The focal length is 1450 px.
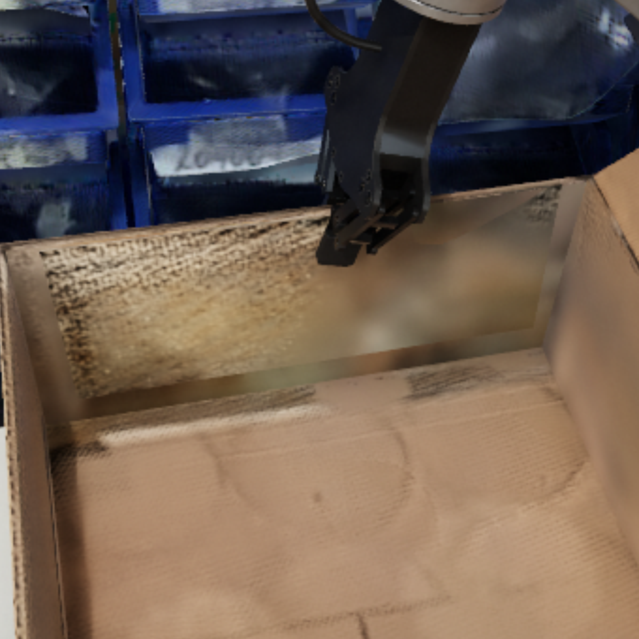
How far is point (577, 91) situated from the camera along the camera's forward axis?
77.3cm

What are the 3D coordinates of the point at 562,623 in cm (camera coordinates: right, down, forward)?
(10.5, 13.2, 63.6)

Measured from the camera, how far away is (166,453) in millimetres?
696

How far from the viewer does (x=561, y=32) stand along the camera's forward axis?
2.448 ft

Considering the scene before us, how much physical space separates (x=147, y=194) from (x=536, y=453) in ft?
0.881

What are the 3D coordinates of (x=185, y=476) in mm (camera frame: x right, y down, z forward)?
(-64, 74, 687)

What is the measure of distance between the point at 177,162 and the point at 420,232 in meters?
0.171

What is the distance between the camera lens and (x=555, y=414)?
0.714 meters

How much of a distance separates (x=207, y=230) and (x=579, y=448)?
8.39 inches

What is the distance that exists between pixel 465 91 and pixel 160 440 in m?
0.242

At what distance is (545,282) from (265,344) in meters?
0.139

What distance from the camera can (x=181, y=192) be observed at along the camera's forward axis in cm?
80.9

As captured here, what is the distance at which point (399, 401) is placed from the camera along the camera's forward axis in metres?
0.719

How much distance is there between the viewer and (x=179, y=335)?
2.209 feet

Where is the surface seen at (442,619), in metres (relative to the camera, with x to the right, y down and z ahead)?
(0.053, 0.131, 0.636)

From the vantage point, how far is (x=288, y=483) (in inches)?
26.95

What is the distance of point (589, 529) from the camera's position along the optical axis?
669 millimetres
